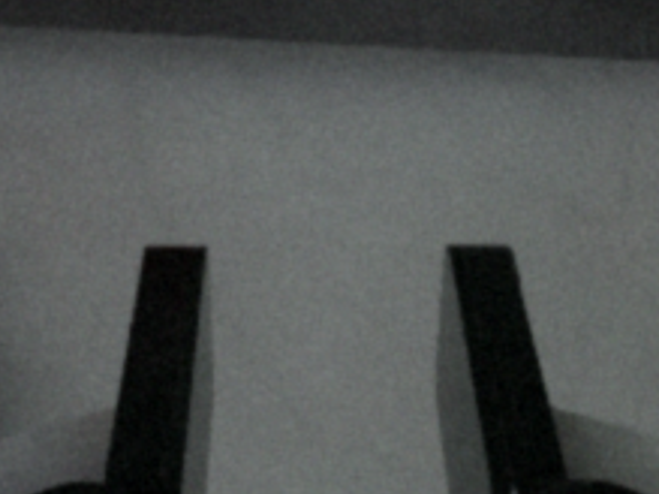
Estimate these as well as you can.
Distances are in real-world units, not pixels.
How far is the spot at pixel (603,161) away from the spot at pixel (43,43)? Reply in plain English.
Around 4.5 inches.
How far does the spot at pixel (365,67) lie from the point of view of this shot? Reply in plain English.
Somewhere near 9.0 inches.
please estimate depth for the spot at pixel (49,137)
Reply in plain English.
Roughly 8.2 inches.
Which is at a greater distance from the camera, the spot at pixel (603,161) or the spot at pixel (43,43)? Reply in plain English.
The spot at pixel (603,161) is deeper.
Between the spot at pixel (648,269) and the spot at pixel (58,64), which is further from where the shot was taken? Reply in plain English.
The spot at pixel (648,269) is further.
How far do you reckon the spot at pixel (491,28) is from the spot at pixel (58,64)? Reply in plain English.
Looks like 3.0 inches.
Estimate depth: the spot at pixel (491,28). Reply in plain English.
Depth: 8.8 inches.
